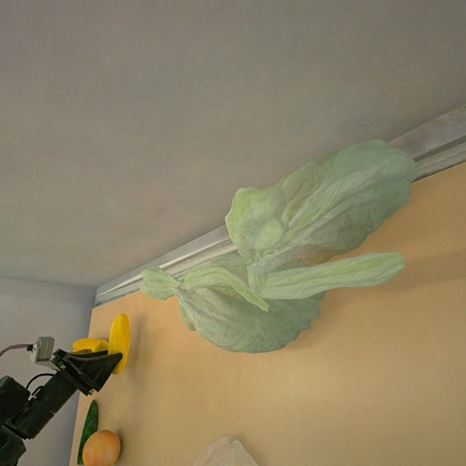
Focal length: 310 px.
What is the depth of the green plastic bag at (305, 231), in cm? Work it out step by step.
Real size ~ 20.0 cm
Opposite edges: (238, 250), (405, 203)
Apparent size = sqrt((405 - 238)**2 + (250 - 203)**2) = 173 px
Depth = focal length * real size / apparent size = 310 * 20.0 / 173 = 35.8 cm
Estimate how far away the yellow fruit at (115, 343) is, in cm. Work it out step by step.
Real size ~ 4.7 cm
Opposite edges: (108, 342), (129, 345)
Apparent size = sqrt((129 - 108)**2 + (345 - 342)**2) = 21 px
Depth = focal length * real size / apparent size = 310 * 4.7 / 21 = 69.4 cm
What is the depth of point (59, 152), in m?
0.403
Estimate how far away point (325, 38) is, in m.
0.272
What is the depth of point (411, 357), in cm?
32.8
